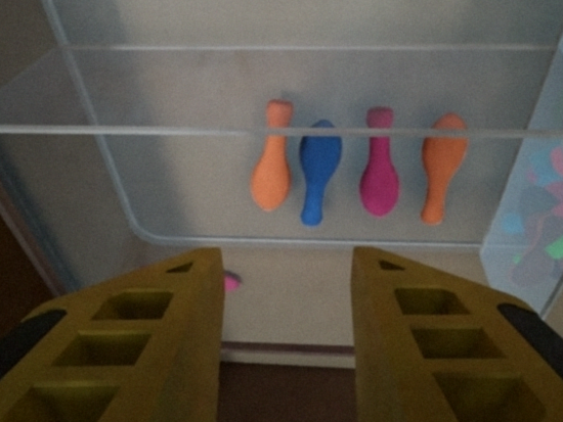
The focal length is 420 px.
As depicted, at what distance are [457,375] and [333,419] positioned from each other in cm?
21.7

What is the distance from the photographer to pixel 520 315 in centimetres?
6.5

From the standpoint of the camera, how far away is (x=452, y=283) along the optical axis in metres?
0.075

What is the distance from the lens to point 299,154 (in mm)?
148

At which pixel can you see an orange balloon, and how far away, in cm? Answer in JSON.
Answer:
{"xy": [273, 189], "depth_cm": 15.8}

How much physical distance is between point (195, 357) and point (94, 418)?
16 millimetres

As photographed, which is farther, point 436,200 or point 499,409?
point 436,200

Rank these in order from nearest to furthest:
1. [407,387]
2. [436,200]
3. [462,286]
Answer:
[407,387]
[462,286]
[436,200]

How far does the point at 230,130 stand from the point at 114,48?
65 millimetres

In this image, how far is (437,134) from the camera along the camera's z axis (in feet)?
0.284

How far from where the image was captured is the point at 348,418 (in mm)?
247

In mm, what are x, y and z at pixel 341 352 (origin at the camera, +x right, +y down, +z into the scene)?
(22, 49, 151)

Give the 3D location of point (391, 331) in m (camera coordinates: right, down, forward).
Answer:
(0.016, 0.017, 0.062)

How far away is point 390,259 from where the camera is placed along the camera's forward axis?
3.40 inches

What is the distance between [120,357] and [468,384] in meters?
0.050

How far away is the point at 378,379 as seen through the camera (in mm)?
63

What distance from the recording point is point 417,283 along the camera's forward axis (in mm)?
76
